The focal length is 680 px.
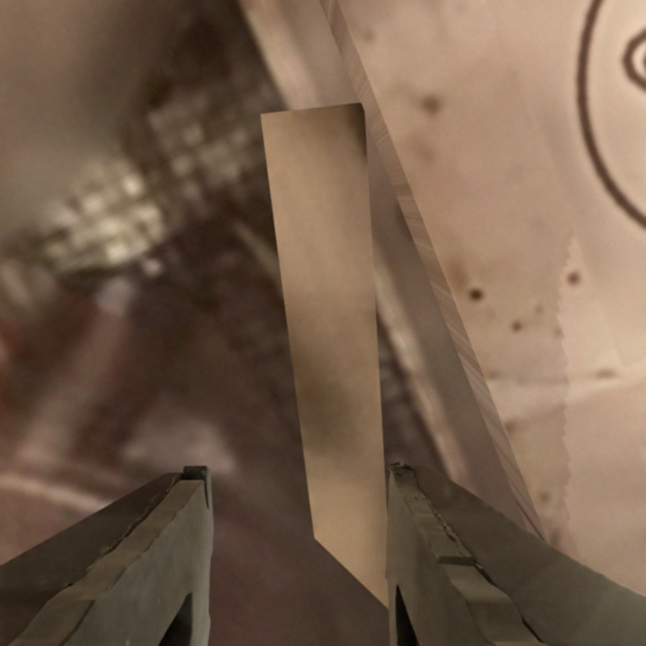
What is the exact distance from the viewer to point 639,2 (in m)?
0.07

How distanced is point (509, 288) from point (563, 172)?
0.041 feet

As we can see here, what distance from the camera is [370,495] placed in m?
0.09

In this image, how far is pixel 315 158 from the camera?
0.08 meters

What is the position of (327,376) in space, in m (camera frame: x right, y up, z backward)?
(0.001, -0.007, -0.084)

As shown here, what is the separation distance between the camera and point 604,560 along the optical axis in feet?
0.25

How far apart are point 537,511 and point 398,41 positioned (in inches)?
2.03

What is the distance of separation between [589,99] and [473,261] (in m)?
0.02

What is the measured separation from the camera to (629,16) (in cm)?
6.5

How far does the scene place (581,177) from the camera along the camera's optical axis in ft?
0.22

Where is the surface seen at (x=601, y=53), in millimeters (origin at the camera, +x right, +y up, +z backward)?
(27, 26, -66)

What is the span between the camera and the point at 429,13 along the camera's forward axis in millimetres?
65

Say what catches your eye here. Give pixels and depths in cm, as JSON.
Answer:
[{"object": "flat tan strip", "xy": [345, 442], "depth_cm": 8.5}]

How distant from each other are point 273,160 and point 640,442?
2.03 inches

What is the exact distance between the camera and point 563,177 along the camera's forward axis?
6.8cm
